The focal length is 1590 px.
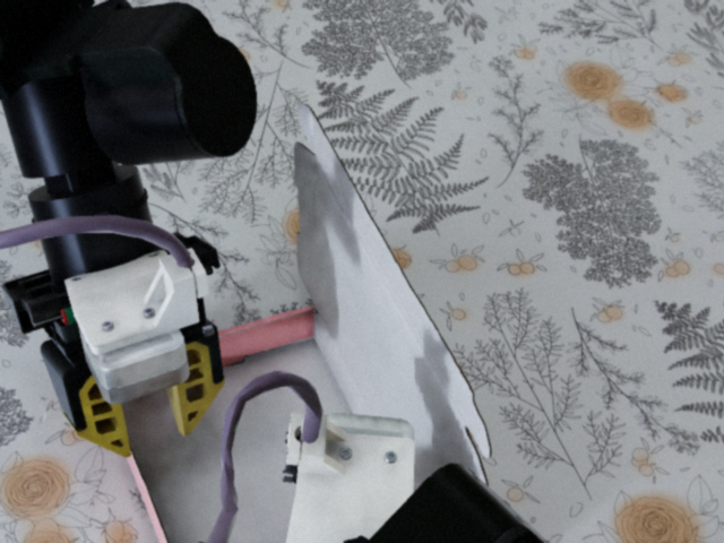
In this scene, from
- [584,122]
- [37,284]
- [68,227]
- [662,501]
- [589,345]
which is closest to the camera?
[68,227]

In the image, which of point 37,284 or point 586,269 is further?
point 586,269

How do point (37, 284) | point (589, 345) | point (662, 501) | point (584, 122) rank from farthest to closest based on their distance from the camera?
point (584, 122) > point (589, 345) > point (662, 501) > point (37, 284)

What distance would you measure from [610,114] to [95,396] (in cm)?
45.5

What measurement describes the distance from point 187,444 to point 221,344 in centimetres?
6.1

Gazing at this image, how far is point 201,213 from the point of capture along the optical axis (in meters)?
1.020

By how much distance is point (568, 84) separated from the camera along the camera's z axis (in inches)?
43.82

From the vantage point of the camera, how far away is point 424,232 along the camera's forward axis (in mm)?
1014

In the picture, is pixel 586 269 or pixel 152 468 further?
pixel 586 269

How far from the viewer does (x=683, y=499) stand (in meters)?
0.882

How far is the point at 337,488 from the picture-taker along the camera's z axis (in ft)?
2.290

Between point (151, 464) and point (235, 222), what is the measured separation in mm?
193

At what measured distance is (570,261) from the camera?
100.0 cm

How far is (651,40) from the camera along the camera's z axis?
1147 millimetres

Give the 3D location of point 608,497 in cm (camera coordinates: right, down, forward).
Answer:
(13.6, 12.5, 88.2)

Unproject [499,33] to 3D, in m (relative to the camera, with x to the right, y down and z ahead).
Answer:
(0.099, -0.171, 1.148)

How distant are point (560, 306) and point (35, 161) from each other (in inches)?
13.99

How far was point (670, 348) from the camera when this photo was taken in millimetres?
955

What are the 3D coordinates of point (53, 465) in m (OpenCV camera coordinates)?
(-0.172, 0.108, 0.886)

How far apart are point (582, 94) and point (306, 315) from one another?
29.6cm

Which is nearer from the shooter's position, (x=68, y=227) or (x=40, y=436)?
(x=68, y=227)

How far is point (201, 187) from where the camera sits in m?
1.036

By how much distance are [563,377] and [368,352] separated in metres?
0.151
